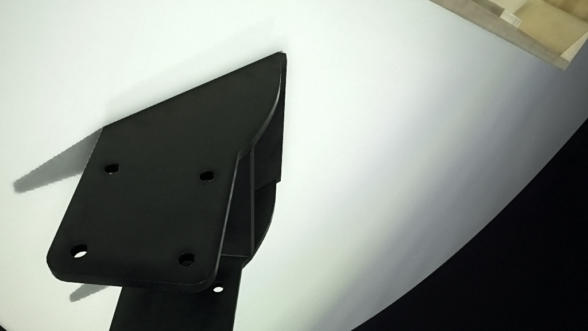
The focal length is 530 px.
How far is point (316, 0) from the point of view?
261mm

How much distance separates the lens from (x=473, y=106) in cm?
47.9

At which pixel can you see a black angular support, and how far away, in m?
(196, 203), 0.197 m

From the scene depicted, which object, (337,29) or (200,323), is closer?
(200,323)

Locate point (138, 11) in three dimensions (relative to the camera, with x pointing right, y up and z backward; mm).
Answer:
(-58, 58, -201)

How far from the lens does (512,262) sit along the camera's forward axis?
1.072 m

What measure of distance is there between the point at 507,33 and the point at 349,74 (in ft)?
0.298

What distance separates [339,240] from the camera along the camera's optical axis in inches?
18.30

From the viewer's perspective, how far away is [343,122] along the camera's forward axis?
1.140ft

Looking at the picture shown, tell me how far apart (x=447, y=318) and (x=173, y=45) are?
0.958m

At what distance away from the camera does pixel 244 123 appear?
0.228 metres

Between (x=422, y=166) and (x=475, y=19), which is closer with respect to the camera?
(x=475, y=19)

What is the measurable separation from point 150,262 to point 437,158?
1.220 feet

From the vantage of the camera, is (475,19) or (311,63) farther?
(311,63)

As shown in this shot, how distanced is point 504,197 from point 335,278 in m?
0.372

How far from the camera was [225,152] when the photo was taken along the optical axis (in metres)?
0.216

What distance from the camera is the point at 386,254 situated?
0.574 metres

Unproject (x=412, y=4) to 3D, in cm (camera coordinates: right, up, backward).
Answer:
(7.0, 9.5, -31.7)
